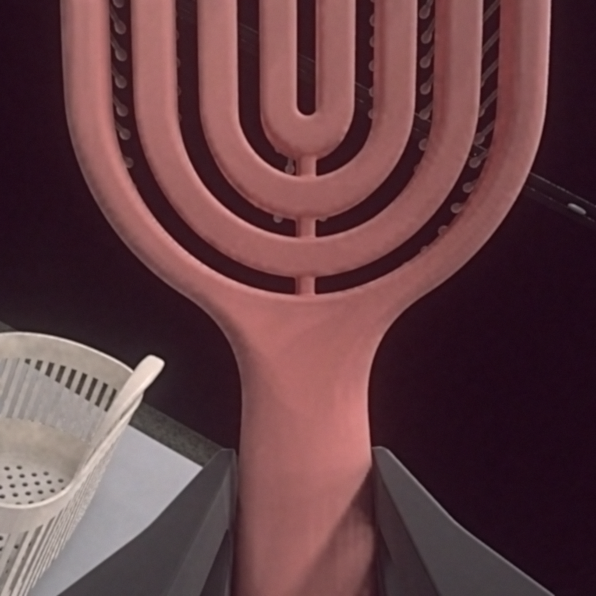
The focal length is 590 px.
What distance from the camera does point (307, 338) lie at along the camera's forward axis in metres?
0.10

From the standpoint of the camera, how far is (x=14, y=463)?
16.85 inches

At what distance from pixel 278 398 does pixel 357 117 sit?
4.252 ft

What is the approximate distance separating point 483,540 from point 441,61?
1.69m

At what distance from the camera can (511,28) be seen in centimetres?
8.8

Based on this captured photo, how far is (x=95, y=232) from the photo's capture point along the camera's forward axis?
1522mm

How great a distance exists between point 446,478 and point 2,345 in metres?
1.32

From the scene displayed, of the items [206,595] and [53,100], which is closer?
[206,595]

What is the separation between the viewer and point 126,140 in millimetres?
1439

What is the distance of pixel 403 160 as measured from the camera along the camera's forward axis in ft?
4.39

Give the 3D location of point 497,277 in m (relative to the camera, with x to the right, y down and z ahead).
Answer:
(0.450, -0.045, 1.324)

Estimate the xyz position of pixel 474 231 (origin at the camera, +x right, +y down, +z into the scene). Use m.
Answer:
(0.028, -0.011, 0.094)

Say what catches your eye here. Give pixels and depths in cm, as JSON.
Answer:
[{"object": "pink hairbrush", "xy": [299, 482], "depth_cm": 10.0}, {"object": "white slotted basket", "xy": [52, 527], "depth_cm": 31.0}]

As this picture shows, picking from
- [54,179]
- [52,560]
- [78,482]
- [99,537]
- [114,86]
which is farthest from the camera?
[54,179]

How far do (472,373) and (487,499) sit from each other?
35.4cm

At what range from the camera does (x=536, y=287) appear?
1329mm

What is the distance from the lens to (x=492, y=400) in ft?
4.66

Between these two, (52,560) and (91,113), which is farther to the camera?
(52,560)
